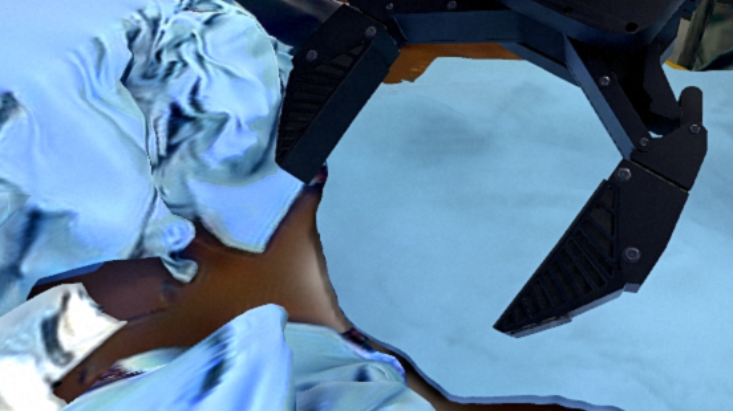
Operator: I want to know how far pixel (17, 329) is from the camera. (in cm) A rough figure will do. Number only.
Robot: 44
Operator: Which of pixel (395, 357) and pixel (271, 32) is at the greater distance from the camera?
Robot: pixel (271, 32)
Operator: From the camera, how far is pixel (355, 294) in cm? A rough figure will do. Number only.
Robot: 49
Operator: How far back from the lens is pixel (92, 94) in cm? A rough figure will do. Number only.
Robot: 56
Operator: How far is pixel (570, 353) from where the picture was taken in cm? A rough figure will do. Number only.
Robot: 43
Operator: Let me know the depth of pixel (27, 113). (in cm) A rough figure will do. Number only.
Robot: 47
Operator: How far is pixel (395, 357) from pixel (17, 329) in cm? A rough figure will do. Number only.
Robot: 28
